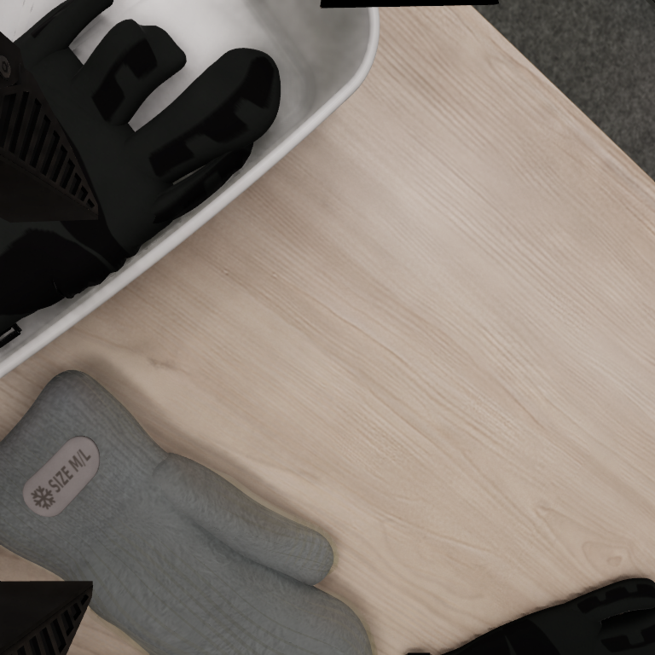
Input: Is the spot at (x=116, y=455) nearer to the camera than the spot at (x=381, y=598), or the other way round?
Output: The spot at (x=116, y=455) is nearer the lens.
Input: From the camera's viewpoint, is the spot at (x=400, y=94) closer in than the spot at (x=196, y=90)? (yes/no)
Output: No
Input: What is the distance between the camera and the spot at (x=147, y=60) in centimetres?
Output: About 26.9 centimetres.
Input: The spot at (x=566, y=155) is how far from the camera in centimetres?
Output: Its depth is about 33.4 centimetres.
Input: At what distance from the camera does the spot at (x=458, y=397) appear in centimetres?
Output: Maybe 33.4 centimetres.
Input: Find the distance between the spot at (x=458, y=397) and the spot at (x=381, y=598). In centimetres, please.
Output: It comes to 11.9 centimetres.
